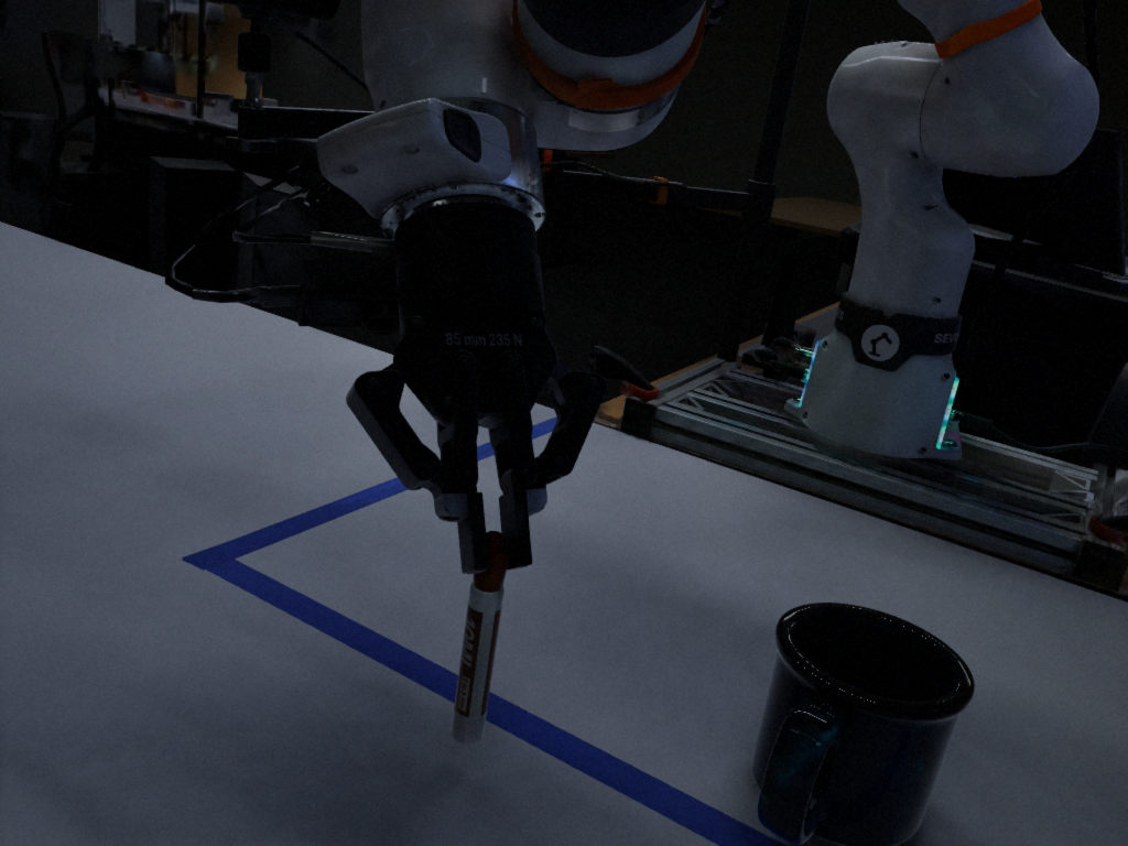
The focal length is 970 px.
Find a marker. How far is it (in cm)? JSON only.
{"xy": [478, 665], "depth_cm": 49.3}
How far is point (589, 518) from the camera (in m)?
0.854
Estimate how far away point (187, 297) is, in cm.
134.8
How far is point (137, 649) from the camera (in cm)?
58.2
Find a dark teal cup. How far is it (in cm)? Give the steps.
Location: (831, 707)
Edges: (762, 713), (948, 747)
Size in pixels = sqrt((948 - 762)^2 + (747 - 713)^2) = 189 px
Actual size: about 9.6 cm
Depth = focal length * actual size / size in pixels = 970 * 9.6 / 189 = 49.3 cm
